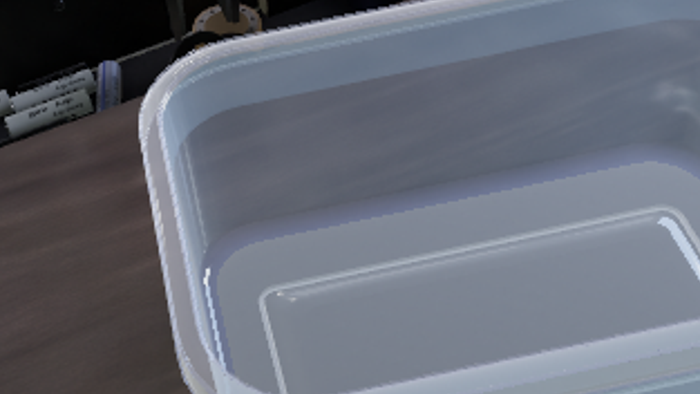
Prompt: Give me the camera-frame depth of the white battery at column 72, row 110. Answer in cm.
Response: 59.3 cm

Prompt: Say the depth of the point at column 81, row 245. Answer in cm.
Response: 33.5 cm

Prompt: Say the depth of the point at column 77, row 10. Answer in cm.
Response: 59.5 cm

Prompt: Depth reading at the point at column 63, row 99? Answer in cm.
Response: 59.3 cm

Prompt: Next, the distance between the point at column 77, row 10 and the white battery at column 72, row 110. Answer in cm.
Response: 5.8 cm

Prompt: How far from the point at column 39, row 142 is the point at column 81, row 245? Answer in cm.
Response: 5.2 cm

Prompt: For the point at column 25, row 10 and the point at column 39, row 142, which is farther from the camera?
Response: the point at column 25, row 10

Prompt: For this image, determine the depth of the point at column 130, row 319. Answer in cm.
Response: 31.6 cm

